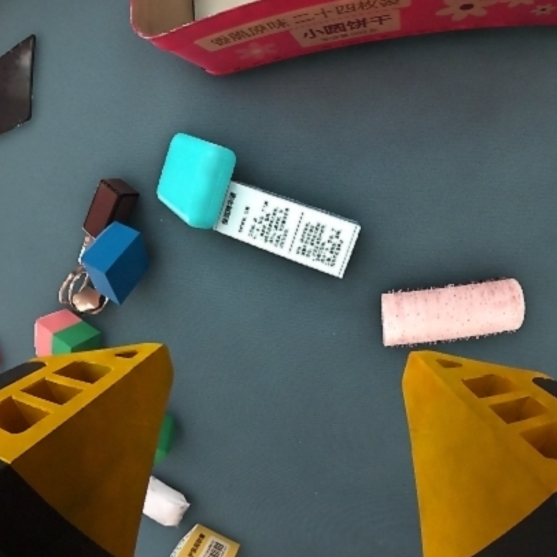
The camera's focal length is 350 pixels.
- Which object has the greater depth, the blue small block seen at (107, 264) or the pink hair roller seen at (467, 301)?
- the blue small block
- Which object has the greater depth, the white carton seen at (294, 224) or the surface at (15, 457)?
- the white carton seen at (294, 224)
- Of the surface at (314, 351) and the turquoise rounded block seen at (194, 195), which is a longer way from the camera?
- the surface at (314, 351)
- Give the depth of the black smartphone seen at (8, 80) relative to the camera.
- approximately 205mm
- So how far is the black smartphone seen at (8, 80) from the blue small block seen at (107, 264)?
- approximately 222mm
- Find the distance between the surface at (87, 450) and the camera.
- approximately 55mm
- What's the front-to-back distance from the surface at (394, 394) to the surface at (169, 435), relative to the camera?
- approximately 29mm
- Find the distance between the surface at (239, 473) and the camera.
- approximately 236mm
